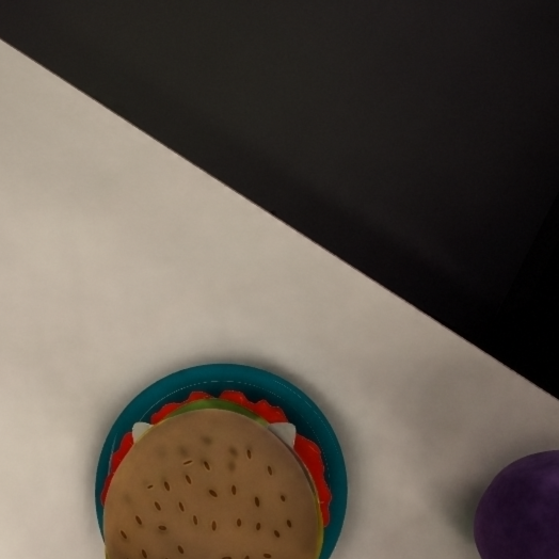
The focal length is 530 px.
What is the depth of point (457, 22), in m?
1.088
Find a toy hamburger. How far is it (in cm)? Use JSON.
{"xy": [242, 497], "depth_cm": 14.9}
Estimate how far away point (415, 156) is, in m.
1.052
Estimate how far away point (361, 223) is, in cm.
103.3
